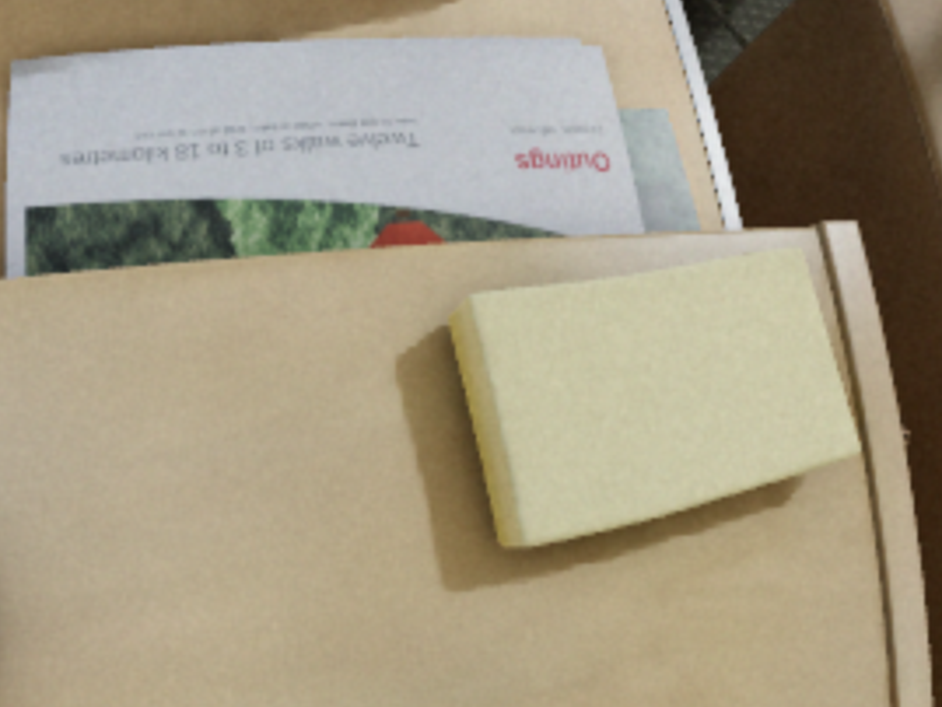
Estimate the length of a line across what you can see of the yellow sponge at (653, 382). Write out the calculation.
Real size: about 6.5 cm
Endpoints: (629, 277), (683, 510)
Apparent size = sqrt((683 - 629)^2 + (510 - 277)^2) = 239 px
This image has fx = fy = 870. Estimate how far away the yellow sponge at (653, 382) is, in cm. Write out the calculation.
Distance from the camera = focal length * real size / apparent size = 870 * 6.5 / 239 = 23.7 cm
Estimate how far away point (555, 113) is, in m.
0.299
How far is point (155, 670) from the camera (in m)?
0.214
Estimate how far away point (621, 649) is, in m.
0.233
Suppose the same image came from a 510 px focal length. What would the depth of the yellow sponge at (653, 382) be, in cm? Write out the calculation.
Distance from the camera = focal length * real size / apparent size = 510 * 6.5 / 239 = 13.9 cm
